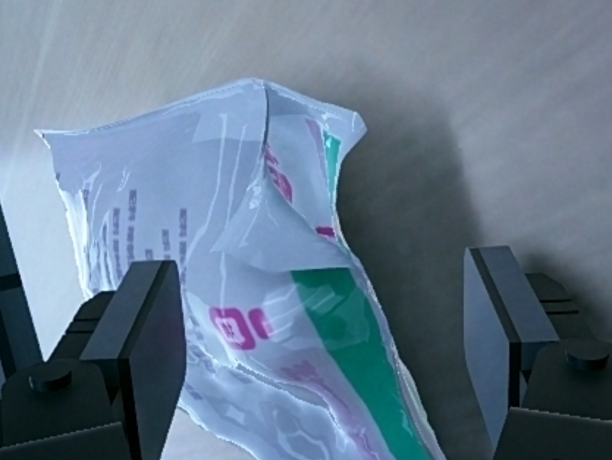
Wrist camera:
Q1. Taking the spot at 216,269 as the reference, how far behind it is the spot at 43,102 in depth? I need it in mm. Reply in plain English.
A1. Around 264 mm deeper.

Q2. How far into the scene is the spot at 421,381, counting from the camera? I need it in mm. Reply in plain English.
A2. Its depth is about 195 mm.

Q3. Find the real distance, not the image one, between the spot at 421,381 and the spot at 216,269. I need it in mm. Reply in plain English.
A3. ~49 mm

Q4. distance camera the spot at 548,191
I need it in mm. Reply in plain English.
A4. That's 148 mm.

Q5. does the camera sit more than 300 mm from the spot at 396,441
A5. no

